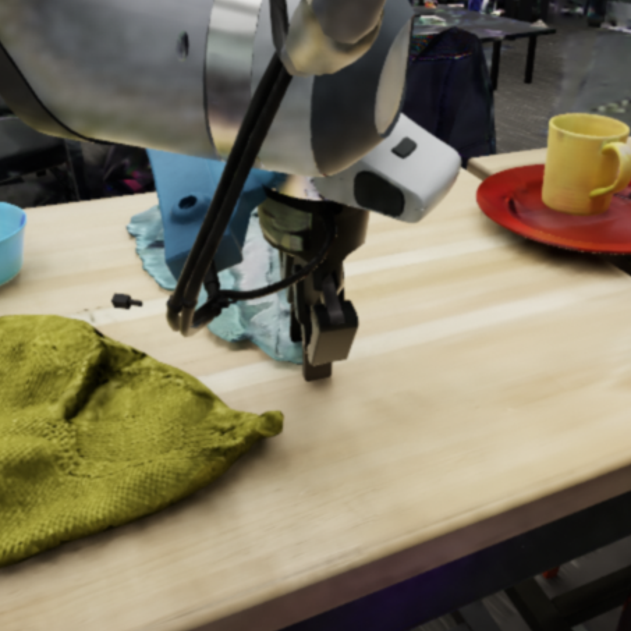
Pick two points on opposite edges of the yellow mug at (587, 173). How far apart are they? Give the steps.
Physical span ≈ 12.7 cm
Opposite edges: (583, 215), (594, 114)
Span in the image = sqrt((594 - 583)^2 + (215 - 114)^2) = 102 px
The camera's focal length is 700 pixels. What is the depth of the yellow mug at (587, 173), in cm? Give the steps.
Depth = focal length * physical span / span in the image = 700 * 12.7 / 102 = 87.2 cm
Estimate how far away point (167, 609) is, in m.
0.371
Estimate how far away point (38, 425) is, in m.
0.451
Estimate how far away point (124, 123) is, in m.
0.301
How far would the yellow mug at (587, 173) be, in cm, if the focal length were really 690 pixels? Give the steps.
Depth = focal length * physical span / span in the image = 690 * 12.7 / 102 = 85.9 cm
